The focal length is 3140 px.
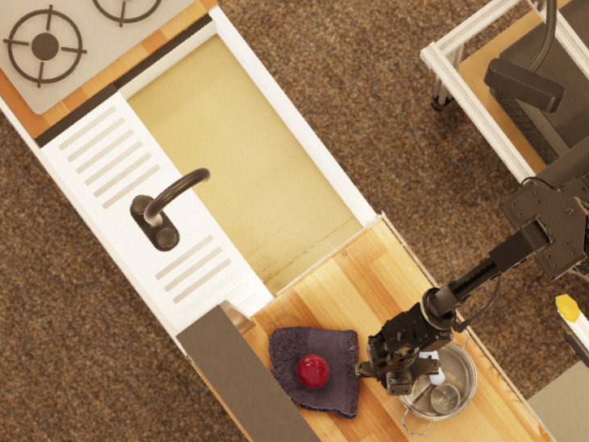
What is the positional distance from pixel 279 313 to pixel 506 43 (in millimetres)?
610

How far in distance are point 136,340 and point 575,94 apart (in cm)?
77.3

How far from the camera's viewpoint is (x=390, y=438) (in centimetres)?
377.9

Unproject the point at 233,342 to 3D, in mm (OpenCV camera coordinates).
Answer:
(-67, 133, 3435)

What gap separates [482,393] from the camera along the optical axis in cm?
378.4

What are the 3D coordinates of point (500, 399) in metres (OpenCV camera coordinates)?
(0.248, 0.215, 3.783)

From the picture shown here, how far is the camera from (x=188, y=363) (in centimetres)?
432.3

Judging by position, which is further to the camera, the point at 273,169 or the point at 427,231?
the point at 427,231

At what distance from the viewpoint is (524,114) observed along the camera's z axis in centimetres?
404.2

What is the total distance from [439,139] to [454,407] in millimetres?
688

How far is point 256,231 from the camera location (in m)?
3.917

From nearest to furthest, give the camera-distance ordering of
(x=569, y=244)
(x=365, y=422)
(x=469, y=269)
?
(x=569, y=244), (x=365, y=422), (x=469, y=269)

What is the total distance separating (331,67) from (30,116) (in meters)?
0.661

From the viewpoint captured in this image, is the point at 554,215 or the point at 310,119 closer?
the point at 554,215

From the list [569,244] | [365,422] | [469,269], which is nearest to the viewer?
[569,244]

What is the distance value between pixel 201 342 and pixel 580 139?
0.698 metres

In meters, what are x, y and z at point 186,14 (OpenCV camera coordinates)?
(-0.132, -0.253, 3.846)

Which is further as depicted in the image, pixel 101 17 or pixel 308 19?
pixel 308 19

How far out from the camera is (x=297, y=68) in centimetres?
437.2

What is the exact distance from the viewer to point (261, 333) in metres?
3.797

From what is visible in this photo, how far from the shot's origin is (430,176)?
4.350 metres

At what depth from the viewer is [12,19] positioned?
384.3cm

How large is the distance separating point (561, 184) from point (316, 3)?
702 millimetres
